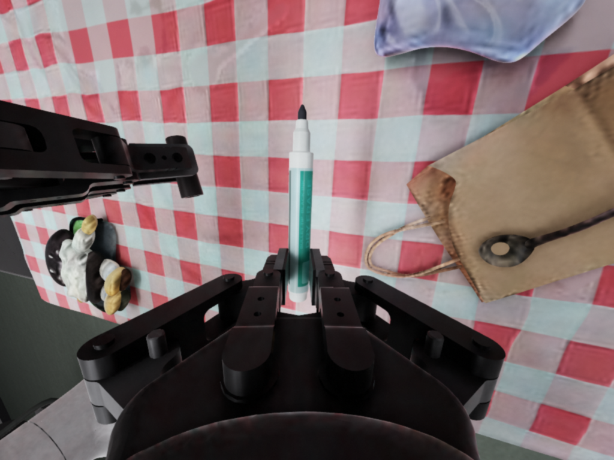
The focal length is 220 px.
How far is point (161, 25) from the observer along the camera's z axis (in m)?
0.274

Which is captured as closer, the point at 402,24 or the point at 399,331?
the point at 399,331

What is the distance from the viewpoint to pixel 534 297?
21.7 centimetres

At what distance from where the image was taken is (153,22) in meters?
0.277

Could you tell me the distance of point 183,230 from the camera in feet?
1.140

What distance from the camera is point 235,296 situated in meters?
0.104

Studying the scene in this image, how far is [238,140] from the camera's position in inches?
10.98

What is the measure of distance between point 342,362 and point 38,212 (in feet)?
2.335

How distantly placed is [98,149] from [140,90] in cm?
27.9

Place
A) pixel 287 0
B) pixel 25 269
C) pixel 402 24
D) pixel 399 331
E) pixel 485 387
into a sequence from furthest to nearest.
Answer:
pixel 25 269 → pixel 287 0 → pixel 402 24 → pixel 399 331 → pixel 485 387

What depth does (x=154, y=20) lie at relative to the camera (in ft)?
0.906

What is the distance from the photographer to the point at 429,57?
0.198m

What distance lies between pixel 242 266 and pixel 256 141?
0.173 m

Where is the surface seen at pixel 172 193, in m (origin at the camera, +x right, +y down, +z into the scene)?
(-0.200, -0.054, 0.336)

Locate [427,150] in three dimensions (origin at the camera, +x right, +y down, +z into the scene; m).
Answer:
(0.116, -0.076, 0.216)

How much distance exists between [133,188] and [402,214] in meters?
0.402

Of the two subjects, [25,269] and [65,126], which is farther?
[25,269]

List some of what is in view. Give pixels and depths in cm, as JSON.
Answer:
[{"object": "black marker cap", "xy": [186, 185], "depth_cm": 16.8}, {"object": "dark spoon", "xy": [521, 243], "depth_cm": 20.1}, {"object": "teal marker", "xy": [300, 190], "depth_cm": 13.6}]
